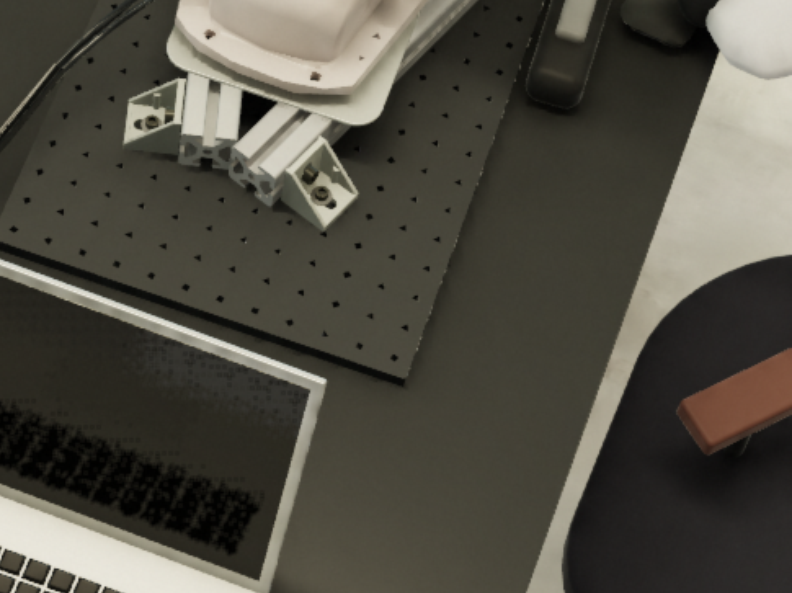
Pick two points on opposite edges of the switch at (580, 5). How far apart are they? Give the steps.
Actual size ~ 4.2 cm
Edge pixels: (550, 0), (607, 10)
Size in pixels = sqrt((607 - 550)**2 + (10 - 0)**2) = 58 px
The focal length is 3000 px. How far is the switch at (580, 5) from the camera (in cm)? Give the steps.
Distance from the camera = focal length * actual size / size in pixels = 3000 * 4.2 / 58 = 217.2 cm
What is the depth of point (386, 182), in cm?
212.8
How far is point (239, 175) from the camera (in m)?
2.108
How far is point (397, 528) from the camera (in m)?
2.012
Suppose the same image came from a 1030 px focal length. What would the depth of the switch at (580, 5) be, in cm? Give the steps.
Distance from the camera = focal length * actual size / size in pixels = 1030 * 4.2 / 58 = 74.6 cm
